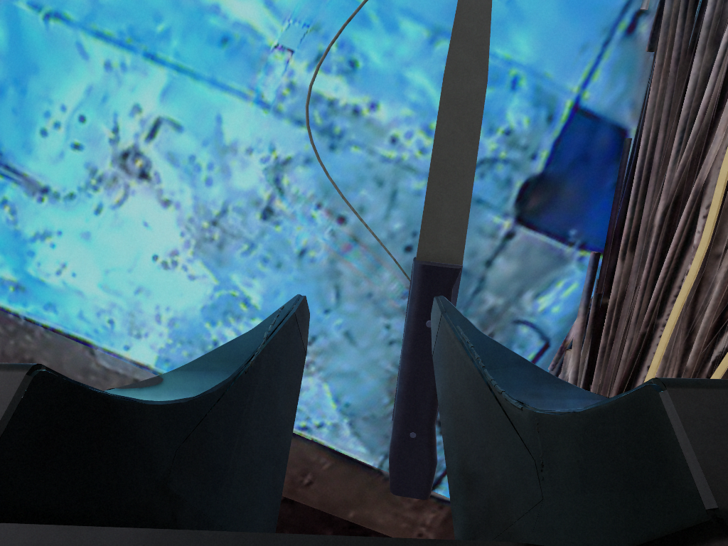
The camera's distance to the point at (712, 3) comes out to 6 inches.
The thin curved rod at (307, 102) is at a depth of 7 inches.
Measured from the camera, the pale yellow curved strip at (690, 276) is 7 inches away.
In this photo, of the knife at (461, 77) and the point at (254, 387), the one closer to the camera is the point at (254, 387).
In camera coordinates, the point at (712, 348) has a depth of 8 inches.
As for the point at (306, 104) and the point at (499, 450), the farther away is the point at (306, 104).
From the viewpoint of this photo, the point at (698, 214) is 7 inches away.
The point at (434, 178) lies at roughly 7 inches from the camera.
